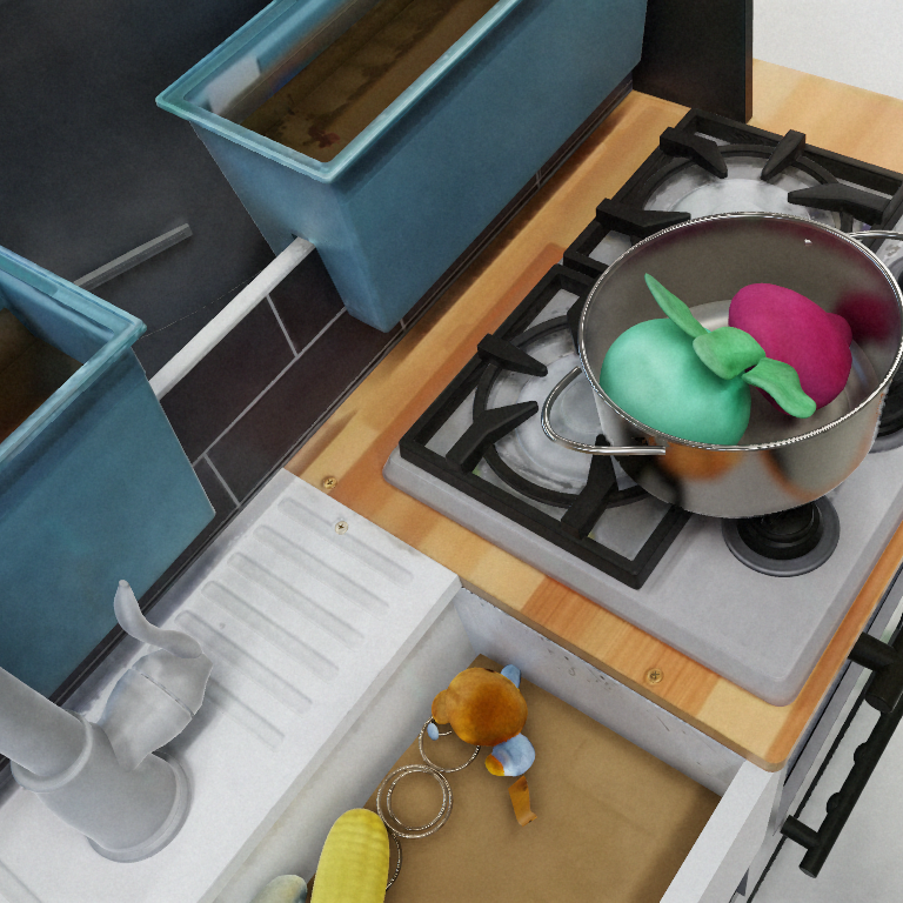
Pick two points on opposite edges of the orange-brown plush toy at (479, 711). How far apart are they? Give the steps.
Actual size ≈ 5.1 cm
Edge pixels: (472, 667), (490, 771)
Size in pixels = √((490 - 472)² + (771 - 667)²) = 106 px
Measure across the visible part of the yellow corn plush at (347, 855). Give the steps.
Actual size ≈ 3.2 cm
Edge pixels: (321, 855), (389, 855)
Size in pixels = 389 - 321 = 68 px
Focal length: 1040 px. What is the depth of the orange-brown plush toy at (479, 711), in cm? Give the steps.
Depth = focal length × actual size / size in pixels = 1040 × 5.1 / 106 = 50.0 cm
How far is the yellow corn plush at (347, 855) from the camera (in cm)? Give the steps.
Depth = focal length × actual size / size in pixels = 1040 × 3.2 / 68 = 48.9 cm
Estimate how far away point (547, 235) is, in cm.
60.1
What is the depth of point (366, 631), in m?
0.47
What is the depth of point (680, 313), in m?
0.41
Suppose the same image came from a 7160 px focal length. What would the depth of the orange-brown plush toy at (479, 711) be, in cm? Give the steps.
Depth = focal length × actual size / size in pixels = 7160 × 5.1 / 106 = 344.5 cm
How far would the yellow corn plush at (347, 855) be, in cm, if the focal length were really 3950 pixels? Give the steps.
Depth = focal length × actual size / size in pixels = 3950 × 3.2 / 68 = 185.9 cm
